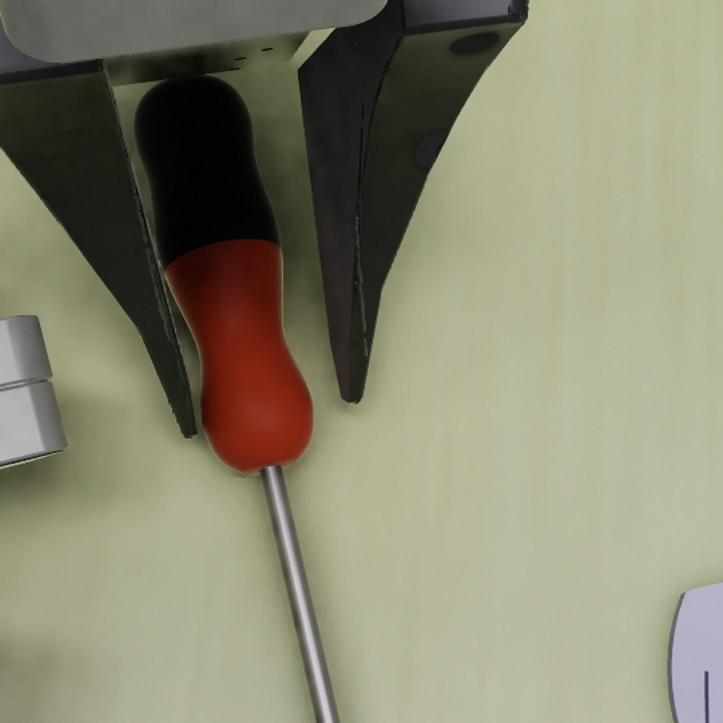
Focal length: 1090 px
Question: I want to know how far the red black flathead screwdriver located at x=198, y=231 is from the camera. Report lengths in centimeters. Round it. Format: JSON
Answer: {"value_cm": 25}

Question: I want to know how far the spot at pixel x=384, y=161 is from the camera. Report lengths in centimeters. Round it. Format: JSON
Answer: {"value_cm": 20}

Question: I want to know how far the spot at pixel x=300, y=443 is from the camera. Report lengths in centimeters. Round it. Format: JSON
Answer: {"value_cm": 25}

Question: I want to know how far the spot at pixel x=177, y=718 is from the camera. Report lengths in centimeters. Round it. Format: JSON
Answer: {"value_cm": 25}

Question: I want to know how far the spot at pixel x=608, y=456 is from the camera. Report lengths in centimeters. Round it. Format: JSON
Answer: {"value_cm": 28}

